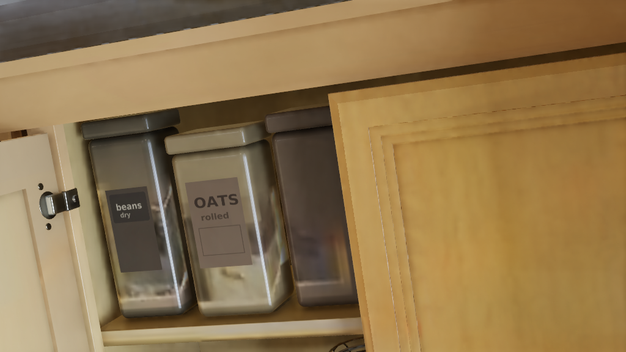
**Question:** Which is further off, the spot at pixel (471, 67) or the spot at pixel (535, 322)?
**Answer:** The spot at pixel (471, 67).

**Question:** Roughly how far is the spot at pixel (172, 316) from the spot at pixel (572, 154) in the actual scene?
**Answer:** 21.0 inches.

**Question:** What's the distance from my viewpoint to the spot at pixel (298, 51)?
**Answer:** 33.7 inches.

